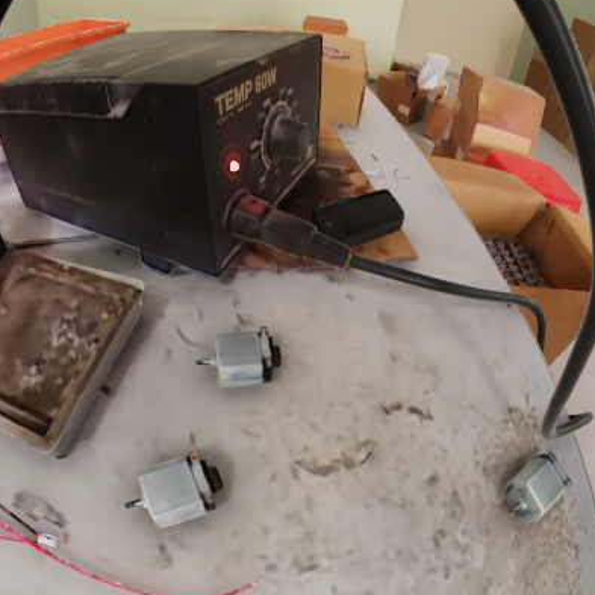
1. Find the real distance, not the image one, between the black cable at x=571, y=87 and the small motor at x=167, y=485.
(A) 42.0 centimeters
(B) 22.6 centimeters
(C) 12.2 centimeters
C
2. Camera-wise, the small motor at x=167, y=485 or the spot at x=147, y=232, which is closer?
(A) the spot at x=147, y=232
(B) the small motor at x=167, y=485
B
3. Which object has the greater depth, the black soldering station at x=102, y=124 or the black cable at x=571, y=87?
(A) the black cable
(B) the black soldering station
B
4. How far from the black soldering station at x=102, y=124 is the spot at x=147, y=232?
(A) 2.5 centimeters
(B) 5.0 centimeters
B
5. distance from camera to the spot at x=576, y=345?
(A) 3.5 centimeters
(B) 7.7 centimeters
B
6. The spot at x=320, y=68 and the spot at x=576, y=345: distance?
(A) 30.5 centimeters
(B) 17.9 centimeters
B
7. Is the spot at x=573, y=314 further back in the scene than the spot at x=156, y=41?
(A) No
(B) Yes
B
